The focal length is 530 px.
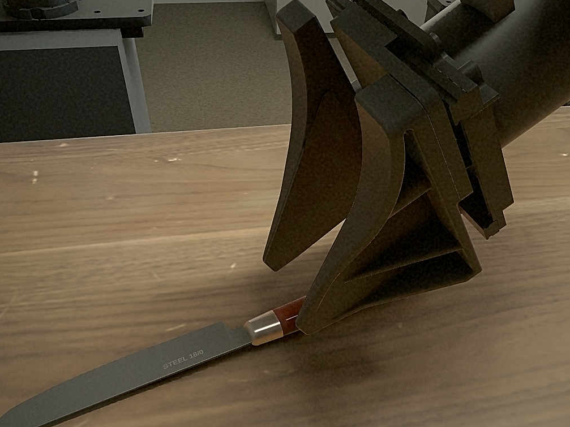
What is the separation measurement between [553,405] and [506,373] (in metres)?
0.023

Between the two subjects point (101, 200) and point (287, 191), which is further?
point (101, 200)

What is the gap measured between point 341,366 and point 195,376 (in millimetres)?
66

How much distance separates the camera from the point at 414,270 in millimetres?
222

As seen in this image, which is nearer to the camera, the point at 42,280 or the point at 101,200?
the point at 42,280

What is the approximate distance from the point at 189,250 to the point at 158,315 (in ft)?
0.147

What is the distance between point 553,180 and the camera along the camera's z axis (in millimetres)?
345

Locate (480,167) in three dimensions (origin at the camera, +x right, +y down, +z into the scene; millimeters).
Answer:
(67, -16, 177)

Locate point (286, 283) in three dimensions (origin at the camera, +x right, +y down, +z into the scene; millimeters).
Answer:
(1, 37, 277)

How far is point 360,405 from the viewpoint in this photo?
0.744ft

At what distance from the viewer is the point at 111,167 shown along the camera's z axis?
0.348m

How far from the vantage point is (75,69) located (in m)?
0.493

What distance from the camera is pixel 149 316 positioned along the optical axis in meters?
0.261

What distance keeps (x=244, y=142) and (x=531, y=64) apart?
0.748 ft

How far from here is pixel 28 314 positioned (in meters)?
0.262

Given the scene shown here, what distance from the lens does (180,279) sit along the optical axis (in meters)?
0.279

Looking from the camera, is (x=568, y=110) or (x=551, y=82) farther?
(x=568, y=110)

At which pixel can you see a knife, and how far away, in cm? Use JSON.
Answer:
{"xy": [101, 380], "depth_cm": 23.2}
